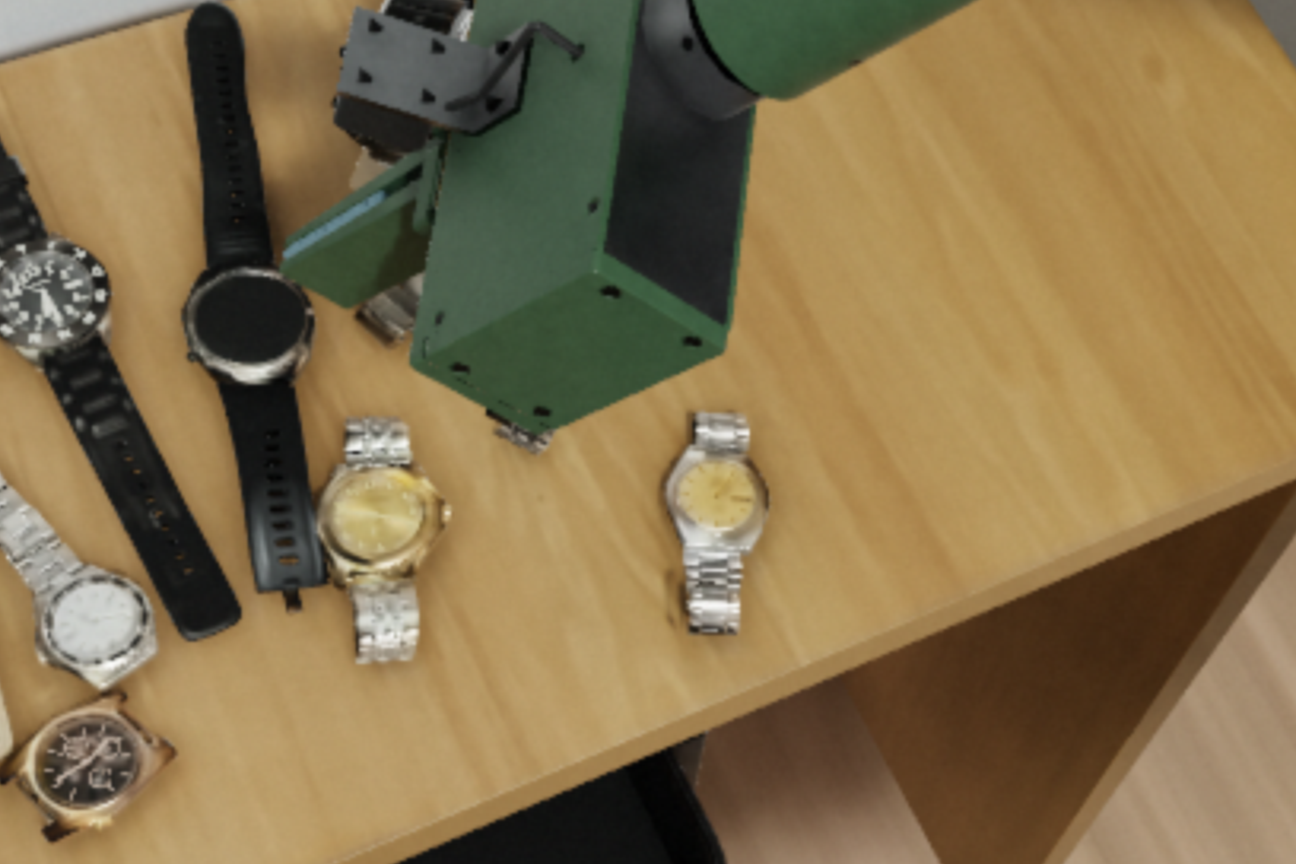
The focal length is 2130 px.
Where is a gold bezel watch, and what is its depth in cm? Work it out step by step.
Pixel: (354, 522)
Opposite edges: (352, 626), (408, 425)
Size in the image = sqrt((408 - 352)**2 + (626 - 425)**2) = 209 px
True size ~ 7.7 cm
Depth = focal length * true size / size in the image = 2130 * 7.7 / 209 = 78.5 cm
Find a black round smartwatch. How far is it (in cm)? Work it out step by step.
Pixel: (258, 363)
Opposite edges: (181, 318), (308, 297)
Size in the image = sqrt((308 - 181)**2 + (318 - 297)**2) = 129 px
True size ~ 4.5 cm
Depth = focal length * true size / size in the image = 2130 * 4.5 / 129 = 74.3 cm
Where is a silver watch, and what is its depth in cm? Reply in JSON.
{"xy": [722, 490], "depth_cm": 77.3}
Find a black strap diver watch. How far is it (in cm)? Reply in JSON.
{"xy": [30, 297], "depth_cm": 76.0}
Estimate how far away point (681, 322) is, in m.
0.498
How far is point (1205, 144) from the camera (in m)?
0.889
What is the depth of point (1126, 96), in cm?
89.3
